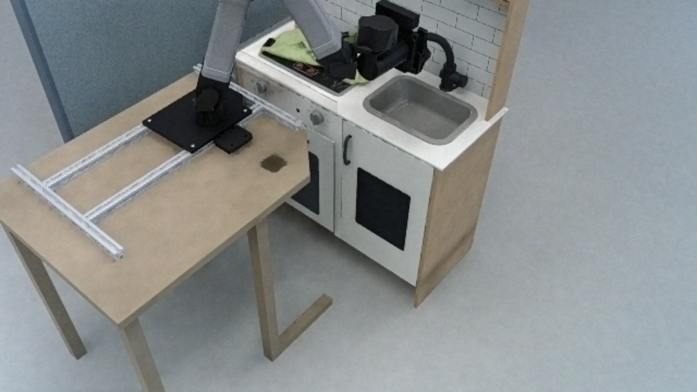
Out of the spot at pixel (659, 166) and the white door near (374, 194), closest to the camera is the white door near (374, 194).
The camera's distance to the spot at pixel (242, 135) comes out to 1.39 m.
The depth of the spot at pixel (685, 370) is 1.66 m.
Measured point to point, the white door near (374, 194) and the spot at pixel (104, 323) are 0.80 m apart.
